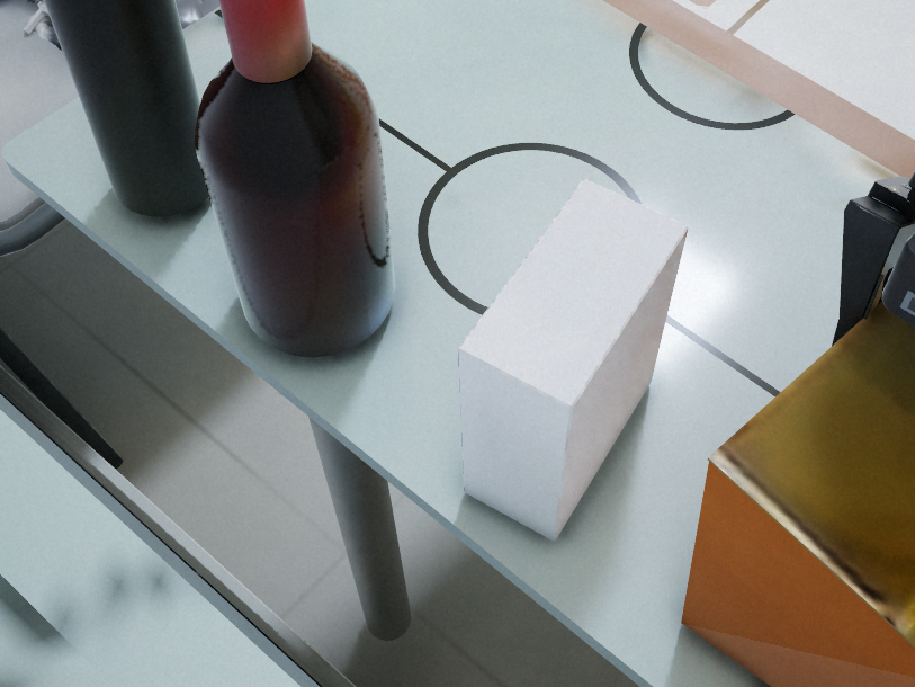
How much jaw opening does the dark bottle at 299,301 require (mm)?
approx. 71 millimeters
